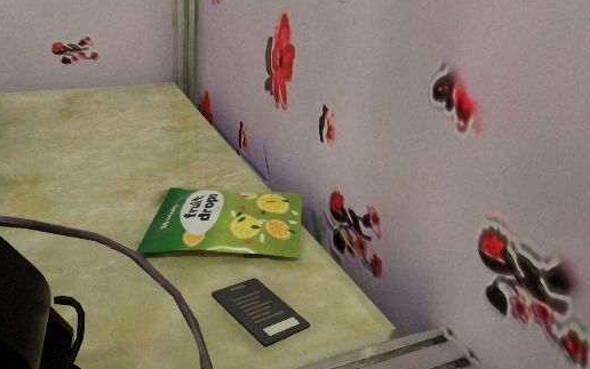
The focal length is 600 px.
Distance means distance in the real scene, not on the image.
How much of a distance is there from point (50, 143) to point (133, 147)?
0.105 metres

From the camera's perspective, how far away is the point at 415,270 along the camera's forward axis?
1.808 feet

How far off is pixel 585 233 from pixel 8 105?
2.728 ft

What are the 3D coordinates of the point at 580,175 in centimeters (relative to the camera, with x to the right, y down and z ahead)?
(18.2, -0.6, 37.3)

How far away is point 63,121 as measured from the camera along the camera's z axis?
88.1 centimetres

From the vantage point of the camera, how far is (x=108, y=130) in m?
0.862

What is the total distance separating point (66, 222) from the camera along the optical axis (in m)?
0.636

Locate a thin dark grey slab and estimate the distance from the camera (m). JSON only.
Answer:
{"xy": [253, 297], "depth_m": 0.535}

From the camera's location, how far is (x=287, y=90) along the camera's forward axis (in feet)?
2.478

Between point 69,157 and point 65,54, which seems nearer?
point 69,157

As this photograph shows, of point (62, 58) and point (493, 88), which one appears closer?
point (493, 88)

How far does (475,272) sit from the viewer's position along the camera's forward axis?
1.563 feet

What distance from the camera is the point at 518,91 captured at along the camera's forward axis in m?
0.411

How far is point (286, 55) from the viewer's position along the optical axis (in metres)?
0.746

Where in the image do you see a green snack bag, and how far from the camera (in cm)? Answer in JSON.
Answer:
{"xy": [280, 237], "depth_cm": 61.4}

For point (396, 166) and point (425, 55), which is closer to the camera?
point (425, 55)

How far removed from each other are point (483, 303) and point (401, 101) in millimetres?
190

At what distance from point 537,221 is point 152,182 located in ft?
1.529

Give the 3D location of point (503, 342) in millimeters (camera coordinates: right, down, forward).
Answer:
(161, 122, 456)
